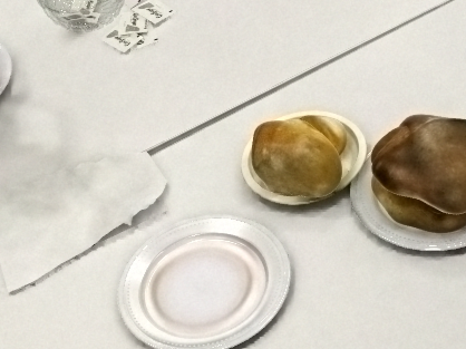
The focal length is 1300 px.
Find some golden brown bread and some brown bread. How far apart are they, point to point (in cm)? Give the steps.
Golden brown bread: pixel (288, 160), depth: about 142.2 cm
Brown bread: pixel (431, 151), depth: about 134.2 cm
Difference in the image plane: about 14.2 cm
Depth difference = 142.2 - 134.2 = 8.0 cm
Straight-line distance = sqrt(difference in the image plane^2 + depth difference^2) = sqrt(14.2^2 + 8.0^2) = 16.3 cm
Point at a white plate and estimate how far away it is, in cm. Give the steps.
Pixel: (236, 284)
Edges: (120, 312), (288, 256)
Size in pixels = sqrt((288 - 120)^2 + (312 - 256)^2) = 177 px
Actual size: about 19.0 cm
Depth = focal length * actual size / size in pixels = 1300 * 19.0 / 177 = 139.5 cm
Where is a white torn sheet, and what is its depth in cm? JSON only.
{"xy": [40, 221], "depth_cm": 152.5}
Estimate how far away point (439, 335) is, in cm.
129.4
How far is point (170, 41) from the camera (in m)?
1.731
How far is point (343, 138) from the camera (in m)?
1.484
